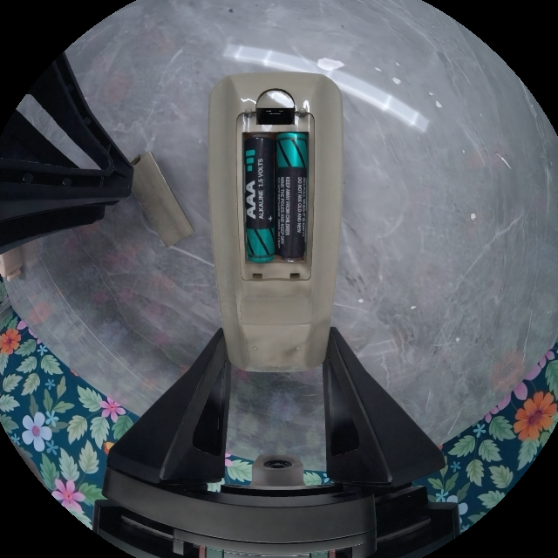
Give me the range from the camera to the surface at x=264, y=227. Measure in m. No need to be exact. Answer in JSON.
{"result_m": 0.07}

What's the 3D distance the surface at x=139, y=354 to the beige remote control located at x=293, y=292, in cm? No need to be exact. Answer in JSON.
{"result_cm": 20}

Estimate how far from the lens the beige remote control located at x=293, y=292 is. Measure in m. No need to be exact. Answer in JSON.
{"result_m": 0.08}

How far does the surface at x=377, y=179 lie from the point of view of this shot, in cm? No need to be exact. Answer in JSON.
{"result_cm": 9}

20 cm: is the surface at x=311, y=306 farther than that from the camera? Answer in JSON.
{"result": false}

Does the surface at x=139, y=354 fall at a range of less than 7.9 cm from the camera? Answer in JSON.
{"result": false}

